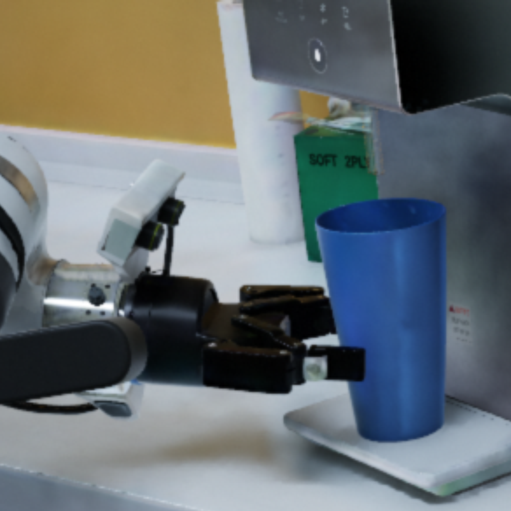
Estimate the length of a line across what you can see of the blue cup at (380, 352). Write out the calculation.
Real span ≈ 16.4 cm
Opposite edges: (380, 199), (380, 442)
Span in pixels = 442 - 199 = 243 px
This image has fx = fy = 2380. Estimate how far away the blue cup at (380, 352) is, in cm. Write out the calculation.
Depth = focal length × real span / span in pixels = 2380 × 16.4 / 243 = 160.6 cm
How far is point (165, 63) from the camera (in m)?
2.342
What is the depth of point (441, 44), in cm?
144.8
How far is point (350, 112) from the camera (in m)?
2.065
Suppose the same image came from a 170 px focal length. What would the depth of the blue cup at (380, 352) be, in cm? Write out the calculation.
Depth = focal length × real span / span in pixels = 170 × 16.4 / 243 = 11.5 cm
